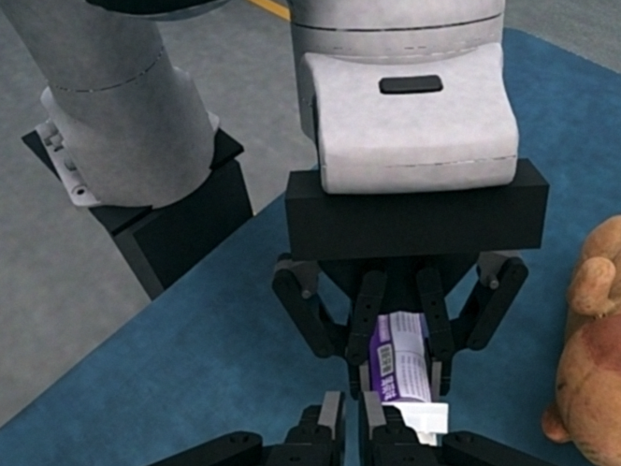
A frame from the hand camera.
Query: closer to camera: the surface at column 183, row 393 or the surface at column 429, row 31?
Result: surface at column 429, row 31
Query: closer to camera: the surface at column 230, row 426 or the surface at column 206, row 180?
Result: surface at column 230, row 426
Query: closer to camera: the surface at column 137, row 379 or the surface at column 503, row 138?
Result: surface at column 503, row 138
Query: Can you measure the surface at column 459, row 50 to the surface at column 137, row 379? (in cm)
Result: 39.2
